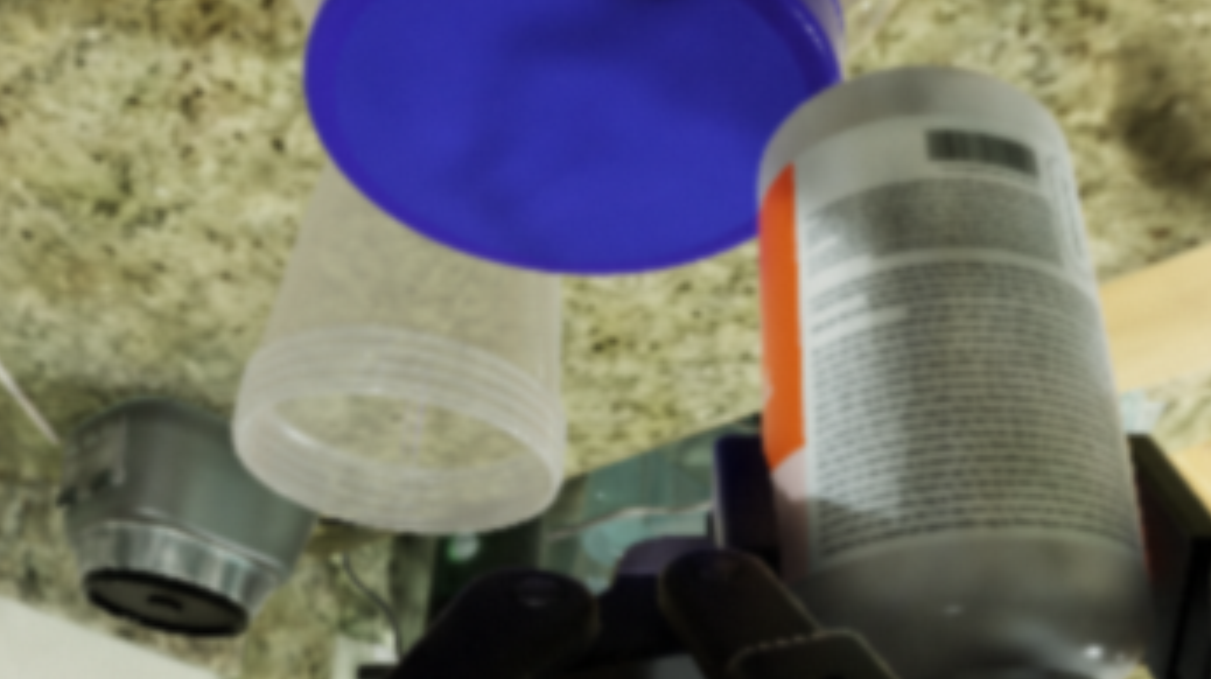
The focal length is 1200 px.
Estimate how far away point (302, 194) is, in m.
0.542
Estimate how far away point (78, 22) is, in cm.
44.3
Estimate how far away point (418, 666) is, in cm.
10.4
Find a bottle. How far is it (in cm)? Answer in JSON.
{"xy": [981, 575], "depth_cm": 12.7}
